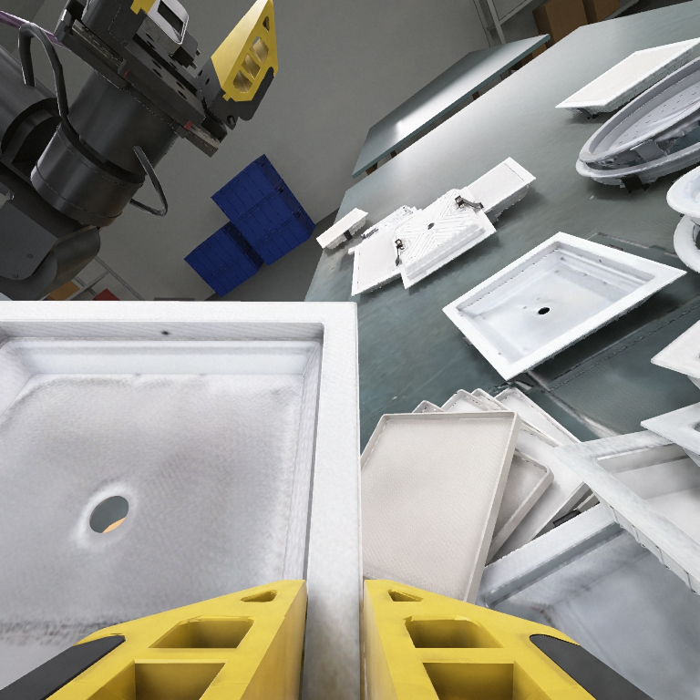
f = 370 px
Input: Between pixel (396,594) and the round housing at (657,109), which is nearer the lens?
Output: Pixel (396,594) sits closer.
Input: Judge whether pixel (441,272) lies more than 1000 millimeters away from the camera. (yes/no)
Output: no
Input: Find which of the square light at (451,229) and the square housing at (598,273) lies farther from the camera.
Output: It would be the square light.
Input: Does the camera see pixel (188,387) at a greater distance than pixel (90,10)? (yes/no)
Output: no
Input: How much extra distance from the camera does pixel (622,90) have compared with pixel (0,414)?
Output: 430 millimeters farther.
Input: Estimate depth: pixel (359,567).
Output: It's about 80 millimeters away.
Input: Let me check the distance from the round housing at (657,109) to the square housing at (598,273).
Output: ~284 millimeters
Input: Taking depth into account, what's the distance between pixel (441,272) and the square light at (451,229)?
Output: Somewhere around 64 millimeters.
